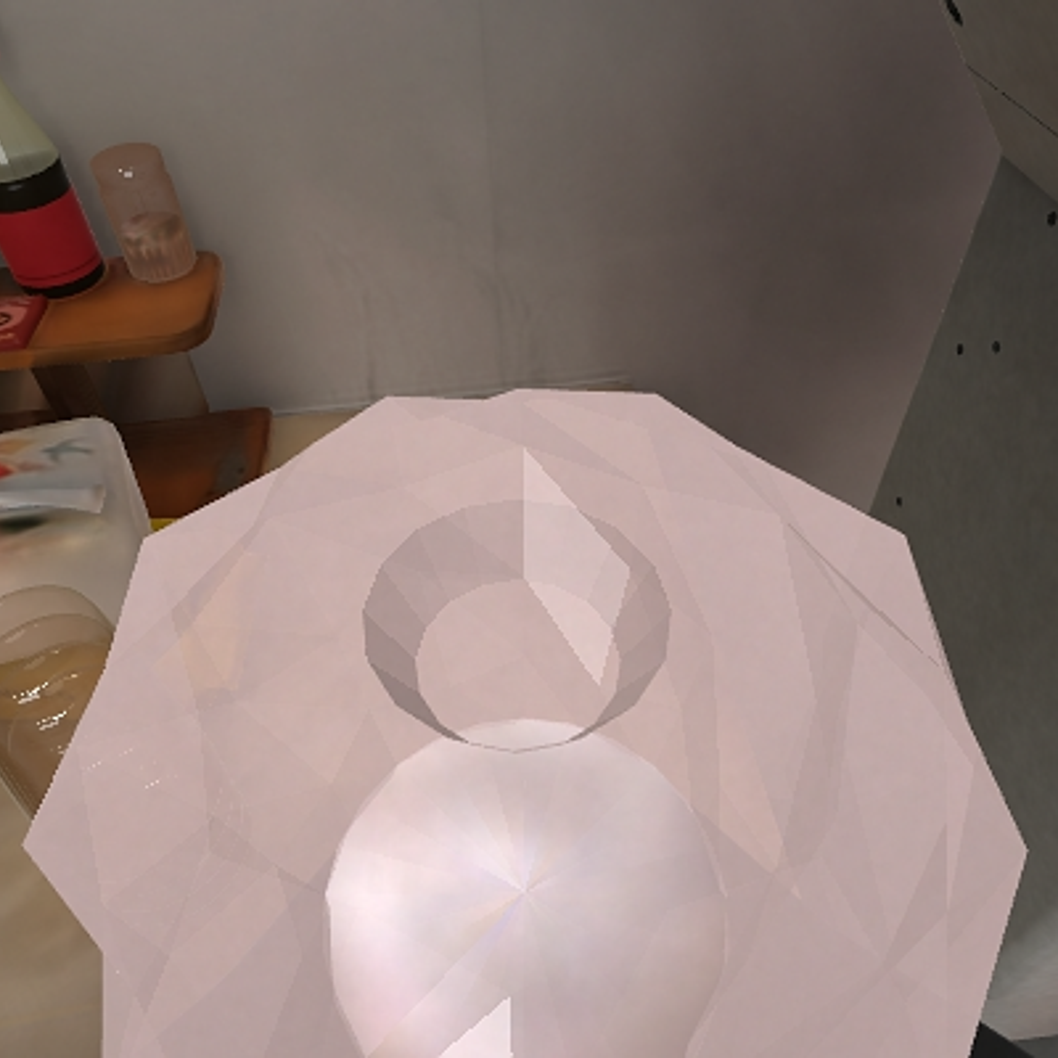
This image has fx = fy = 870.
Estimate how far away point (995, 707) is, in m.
0.310
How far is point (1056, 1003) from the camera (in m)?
0.394
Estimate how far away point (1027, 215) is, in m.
0.267
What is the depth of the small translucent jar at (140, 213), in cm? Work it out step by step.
Actual size ≈ 4.0 cm
Endpoints: (111, 223), (178, 201)
Apparent size = √((178 − 111)² + (223 − 201)²) = 71 px
Distance from the camera = focal length × actual size ÷ apparent size = 870 × 4.0 ÷ 71 = 49.0 cm
